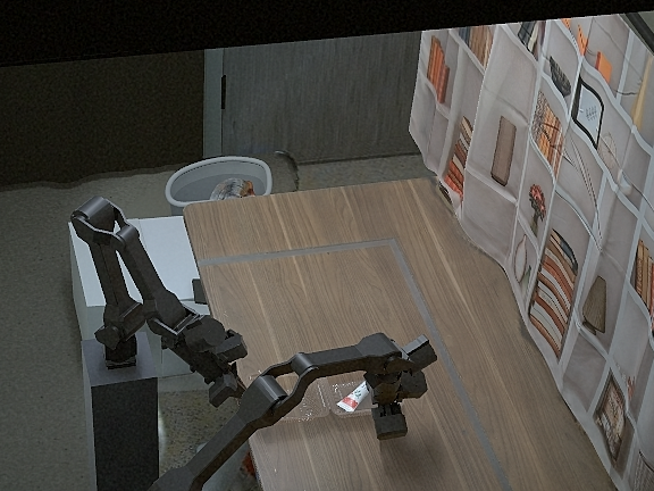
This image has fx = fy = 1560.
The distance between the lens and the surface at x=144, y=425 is 338 cm.
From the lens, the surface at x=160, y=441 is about 431 cm away.
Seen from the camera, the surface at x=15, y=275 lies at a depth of 479 cm.
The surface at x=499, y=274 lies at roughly 360 cm from the camera.
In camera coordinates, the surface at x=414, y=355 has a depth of 304 cm.
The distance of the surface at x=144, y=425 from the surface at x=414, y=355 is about 68 cm.
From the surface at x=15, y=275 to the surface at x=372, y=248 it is 156 cm.
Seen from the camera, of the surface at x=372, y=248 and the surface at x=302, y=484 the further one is the surface at x=372, y=248.
